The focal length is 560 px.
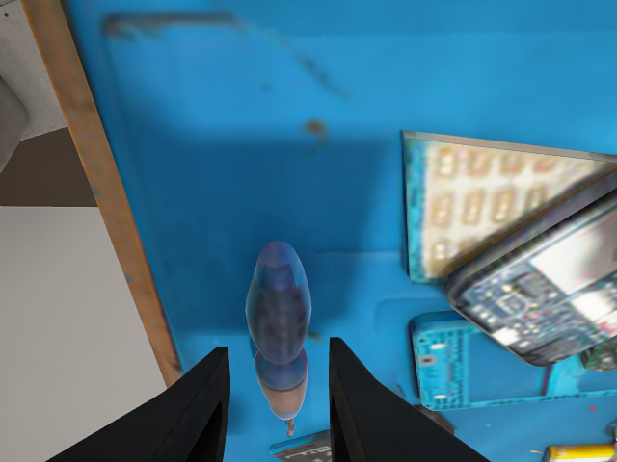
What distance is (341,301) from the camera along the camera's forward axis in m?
0.159

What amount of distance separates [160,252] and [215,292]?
2.0 cm

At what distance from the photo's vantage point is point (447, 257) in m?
0.141

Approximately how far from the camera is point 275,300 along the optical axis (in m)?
0.134

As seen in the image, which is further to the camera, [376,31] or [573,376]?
[573,376]

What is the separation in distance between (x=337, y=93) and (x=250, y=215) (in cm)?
3.9

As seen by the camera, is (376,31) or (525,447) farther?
(525,447)

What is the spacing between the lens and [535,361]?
15.9cm

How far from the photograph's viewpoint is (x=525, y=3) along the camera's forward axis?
98 mm

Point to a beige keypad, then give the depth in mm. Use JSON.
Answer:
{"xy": [450, 185], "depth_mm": 124}

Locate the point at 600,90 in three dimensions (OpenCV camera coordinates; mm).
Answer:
(58, -28, 111)

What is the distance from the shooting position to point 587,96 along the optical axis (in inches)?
4.39

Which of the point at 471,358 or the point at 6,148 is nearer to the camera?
the point at 471,358

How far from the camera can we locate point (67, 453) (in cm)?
8.6

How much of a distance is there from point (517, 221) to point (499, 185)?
13 millimetres

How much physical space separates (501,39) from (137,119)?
0.240 feet

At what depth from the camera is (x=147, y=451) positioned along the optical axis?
86mm

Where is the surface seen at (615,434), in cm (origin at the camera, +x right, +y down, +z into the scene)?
(11.9, 7.9, 21.7)
